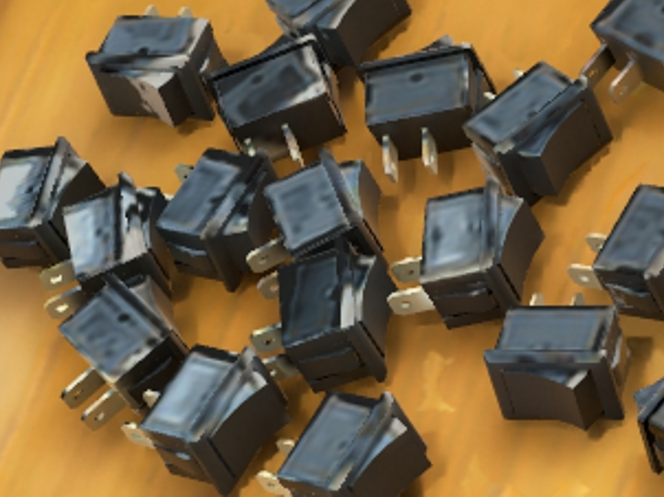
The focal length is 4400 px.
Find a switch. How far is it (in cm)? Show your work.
Pixel: (517, 150)
Endpoints: (501, 92), (577, 168)
Apparent span = √((577 − 501)² + (168 − 92)²) = 107 px
Real span ≈ 1.9 cm
Depth = focal length × real span / apparent span = 4400 × 1.9 / 107 = 78.1 cm
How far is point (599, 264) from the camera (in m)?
0.722
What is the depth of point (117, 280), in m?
0.750
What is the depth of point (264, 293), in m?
0.749
